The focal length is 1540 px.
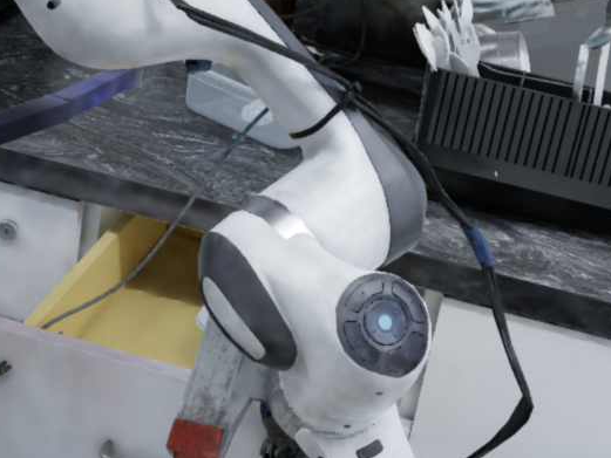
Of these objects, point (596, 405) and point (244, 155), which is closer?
point (596, 405)

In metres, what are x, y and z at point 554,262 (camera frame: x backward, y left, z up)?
(-1.605, -0.259, -0.035)

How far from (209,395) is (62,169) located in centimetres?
53.1

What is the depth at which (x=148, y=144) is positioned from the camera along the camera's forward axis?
171.0 cm

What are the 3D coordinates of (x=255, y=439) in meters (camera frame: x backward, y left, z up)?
(-1.359, 0.045, -0.187)

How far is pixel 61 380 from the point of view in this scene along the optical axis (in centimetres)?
138.2

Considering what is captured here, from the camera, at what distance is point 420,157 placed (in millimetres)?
1154

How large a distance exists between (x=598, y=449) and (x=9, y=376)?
62.4cm

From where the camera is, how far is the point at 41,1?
1.03m

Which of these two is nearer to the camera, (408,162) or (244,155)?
(408,162)

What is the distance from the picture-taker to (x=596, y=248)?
1658 mm

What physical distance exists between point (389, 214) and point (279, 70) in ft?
0.43

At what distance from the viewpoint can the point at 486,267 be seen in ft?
3.95

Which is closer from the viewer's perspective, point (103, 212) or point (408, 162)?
point (408, 162)

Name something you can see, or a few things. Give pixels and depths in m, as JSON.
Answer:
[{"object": "black dish rack", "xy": [509, 120], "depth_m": 1.617}]

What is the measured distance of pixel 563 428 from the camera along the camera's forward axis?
1615mm

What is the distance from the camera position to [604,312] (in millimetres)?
1547

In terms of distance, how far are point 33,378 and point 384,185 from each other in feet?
1.47
